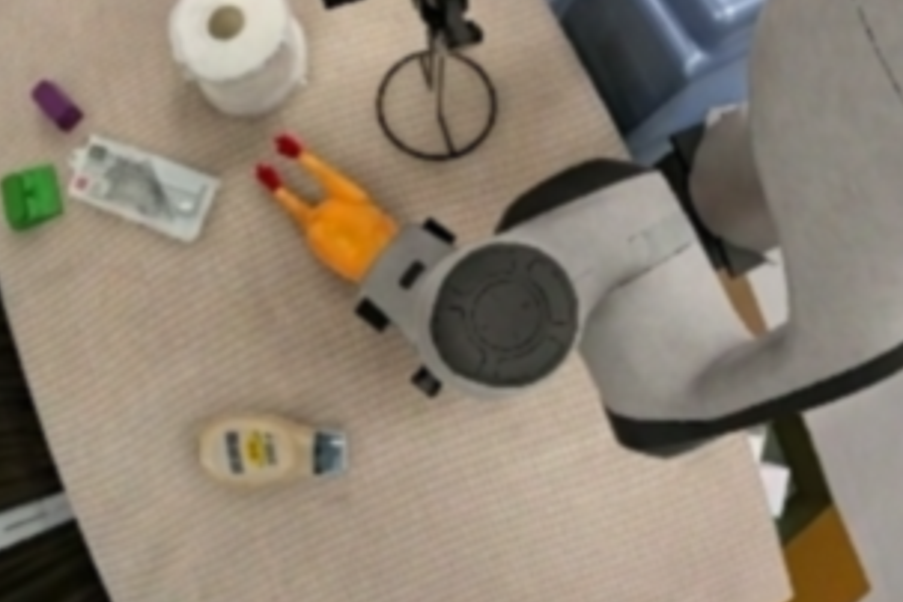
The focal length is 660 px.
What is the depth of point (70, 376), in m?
0.687
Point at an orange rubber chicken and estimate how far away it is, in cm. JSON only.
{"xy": [359, 242], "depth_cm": 62.1}
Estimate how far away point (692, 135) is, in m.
0.656
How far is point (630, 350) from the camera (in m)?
0.329
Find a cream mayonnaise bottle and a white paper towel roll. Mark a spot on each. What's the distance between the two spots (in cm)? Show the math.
Cream mayonnaise bottle: pixel (260, 466), depth ~ 61.2 cm
White paper towel roll: pixel (248, 75), depth ~ 62.6 cm
Difference in the image plane ~ 38.2 cm
Depth difference = 62.6 - 61.2 = 1.4 cm
Total distance = sqrt(difference in the image plane**2 + depth difference**2) = sqrt(38.2**2 + 1.4**2) = 38.2 cm
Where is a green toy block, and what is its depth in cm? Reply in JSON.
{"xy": [40, 189], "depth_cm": 71.1}
